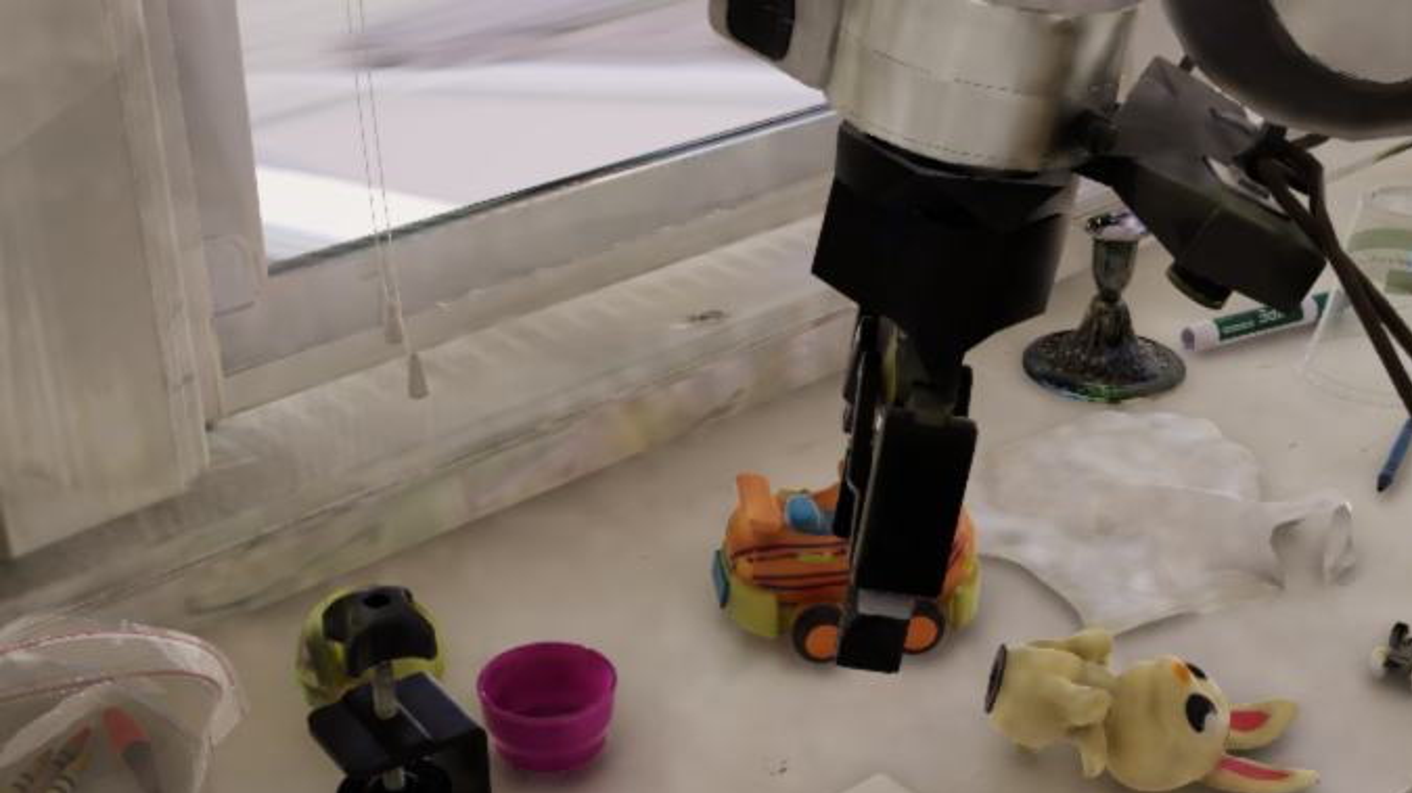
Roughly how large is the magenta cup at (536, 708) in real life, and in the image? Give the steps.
Real size ≈ 5.4 cm
Opposite edges: (481, 708), (614, 708)
Size in pixels = 614 − 481 = 133 px
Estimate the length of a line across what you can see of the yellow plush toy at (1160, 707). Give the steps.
Real size ≈ 5.6 cm
Opposite edges: (1135, 788), (1176, 657)
Size in pixels = √((1176 − 1135)² + (788 − 657)²) = 137 px
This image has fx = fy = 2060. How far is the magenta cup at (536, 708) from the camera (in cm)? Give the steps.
Distance from the camera = focal length × real size / size in pixels = 2060 × 5.4 / 133 = 83.6 cm
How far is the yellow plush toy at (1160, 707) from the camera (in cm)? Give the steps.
Distance from the camera = focal length × real size / size in pixels = 2060 × 5.6 / 137 = 84.2 cm
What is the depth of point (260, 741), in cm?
87.4
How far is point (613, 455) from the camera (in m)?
1.09
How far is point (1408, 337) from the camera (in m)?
0.57
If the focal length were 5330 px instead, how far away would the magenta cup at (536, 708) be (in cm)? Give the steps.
Distance from the camera = focal length × real size / size in pixels = 5330 × 5.4 / 133 = 216.4 cm
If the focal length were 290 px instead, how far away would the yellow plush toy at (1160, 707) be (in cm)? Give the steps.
Distance from the camera = focal length × real size / size in pixels = 290 × 5.6 / 137 = 11.9 cm
